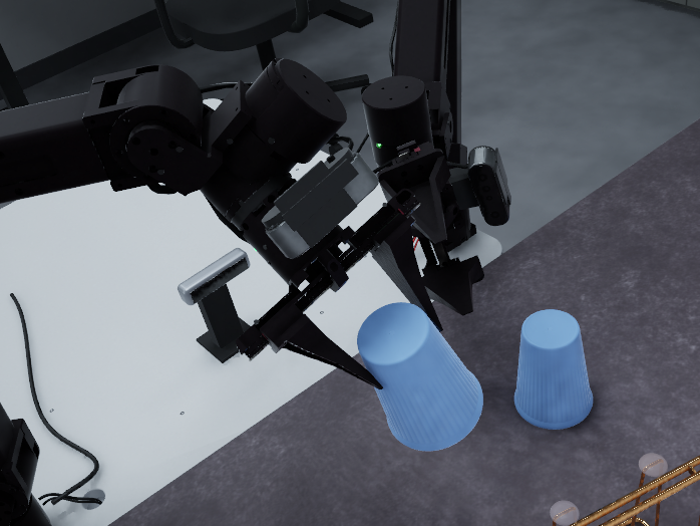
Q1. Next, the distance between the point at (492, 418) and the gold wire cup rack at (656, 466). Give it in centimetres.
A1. 25.7 cm.

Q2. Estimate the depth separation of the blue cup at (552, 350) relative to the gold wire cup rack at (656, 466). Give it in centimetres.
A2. 16.2 cm.

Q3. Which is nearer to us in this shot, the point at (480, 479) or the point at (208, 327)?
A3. The point at (480, 479).

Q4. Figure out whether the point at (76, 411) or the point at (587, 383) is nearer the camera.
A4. The point at (587, 383).

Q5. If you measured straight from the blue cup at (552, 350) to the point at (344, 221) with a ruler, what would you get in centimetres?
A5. 46.6 cm.

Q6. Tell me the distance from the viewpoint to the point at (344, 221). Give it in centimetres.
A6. 120.3 cm.

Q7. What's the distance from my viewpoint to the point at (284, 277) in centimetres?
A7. 61.7 cm.

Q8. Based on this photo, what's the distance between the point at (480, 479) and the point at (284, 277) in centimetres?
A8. 34.1 cm.

